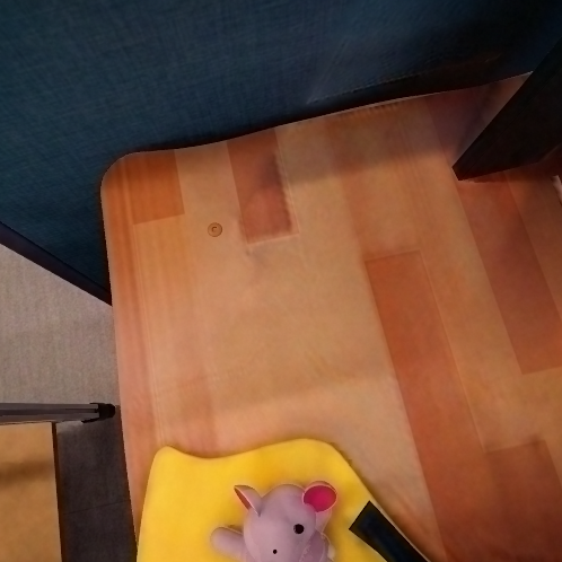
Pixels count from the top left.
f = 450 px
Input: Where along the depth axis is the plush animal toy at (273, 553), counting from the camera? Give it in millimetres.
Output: Roughly 169mm
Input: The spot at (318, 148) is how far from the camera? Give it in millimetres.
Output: Roughly 264mm
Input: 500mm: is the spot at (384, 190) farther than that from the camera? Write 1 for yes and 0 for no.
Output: 0
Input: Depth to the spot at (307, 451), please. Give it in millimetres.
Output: Roughly 215mm
